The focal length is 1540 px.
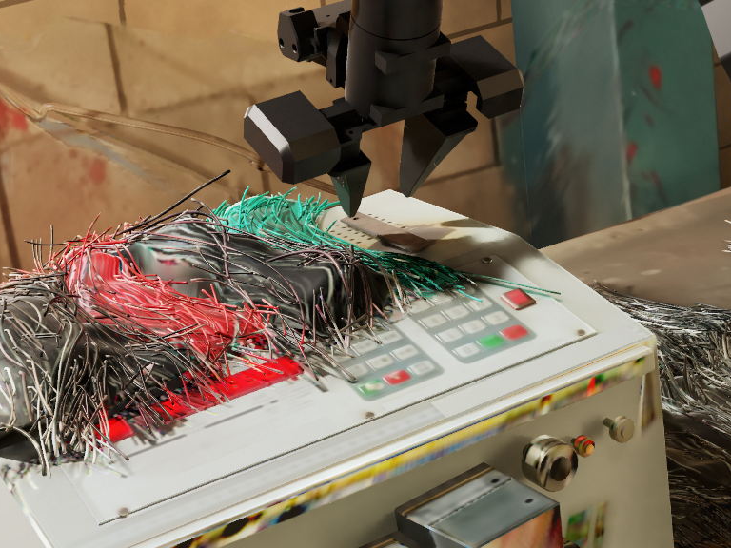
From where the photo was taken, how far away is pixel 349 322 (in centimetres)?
94.0

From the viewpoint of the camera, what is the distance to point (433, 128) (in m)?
1.029

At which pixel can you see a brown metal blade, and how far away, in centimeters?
(385, 230), 107.7 centimeters

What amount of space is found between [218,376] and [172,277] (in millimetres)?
153

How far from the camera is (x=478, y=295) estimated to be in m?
0.980

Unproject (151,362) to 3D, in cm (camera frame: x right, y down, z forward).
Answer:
(-12.4, 5.2, 89.3)

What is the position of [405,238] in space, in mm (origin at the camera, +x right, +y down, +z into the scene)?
(27, -24, 1056)

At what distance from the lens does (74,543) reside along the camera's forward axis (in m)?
0.792

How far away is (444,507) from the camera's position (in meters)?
0.860

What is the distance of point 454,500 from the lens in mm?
864

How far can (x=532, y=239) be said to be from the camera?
2.379 meters

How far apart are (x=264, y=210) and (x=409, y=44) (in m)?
0.237

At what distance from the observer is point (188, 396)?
2.903ft

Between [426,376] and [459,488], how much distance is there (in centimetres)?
7.2

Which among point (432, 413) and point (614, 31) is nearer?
point (432, 413)

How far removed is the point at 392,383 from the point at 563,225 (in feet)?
4.496

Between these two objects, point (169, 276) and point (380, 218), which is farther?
point (380, 218)

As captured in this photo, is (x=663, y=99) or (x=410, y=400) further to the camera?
(x=663, y=99)
